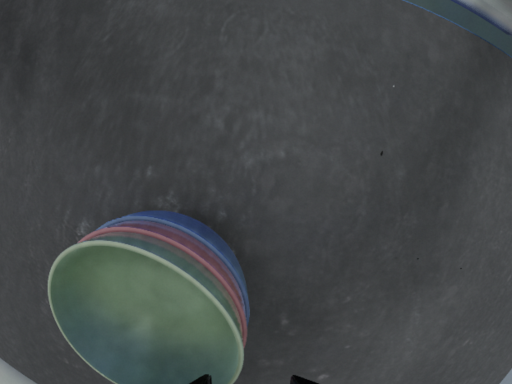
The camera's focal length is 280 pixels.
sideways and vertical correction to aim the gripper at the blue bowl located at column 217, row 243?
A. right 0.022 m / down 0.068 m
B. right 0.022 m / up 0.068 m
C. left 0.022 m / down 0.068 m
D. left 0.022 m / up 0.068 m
D
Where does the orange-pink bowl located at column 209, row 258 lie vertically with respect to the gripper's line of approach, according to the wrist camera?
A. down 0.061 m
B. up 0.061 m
B
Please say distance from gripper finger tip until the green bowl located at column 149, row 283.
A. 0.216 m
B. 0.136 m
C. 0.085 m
B
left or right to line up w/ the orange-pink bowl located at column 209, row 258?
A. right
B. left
B
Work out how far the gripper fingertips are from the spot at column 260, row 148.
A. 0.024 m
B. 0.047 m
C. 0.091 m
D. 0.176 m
D
